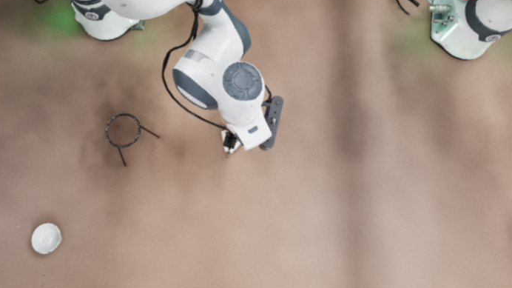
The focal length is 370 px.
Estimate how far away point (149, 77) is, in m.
1.040
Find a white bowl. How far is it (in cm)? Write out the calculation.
Position in the image: (46, 238)
Edge pixels: (36, 228), (55, 247)
Apparent span = sqrt((55 - 36)^2 + (247 - 228)^2) = 27 px
Real span ≈ 6.5 cm
Depth = focal length * real span / apparent span = 370 * 6.5 / 27 = 89.1 cm
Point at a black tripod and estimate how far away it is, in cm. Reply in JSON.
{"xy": [128, 115], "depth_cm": 87.1}
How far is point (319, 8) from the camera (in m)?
1.129
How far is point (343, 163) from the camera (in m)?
0.976
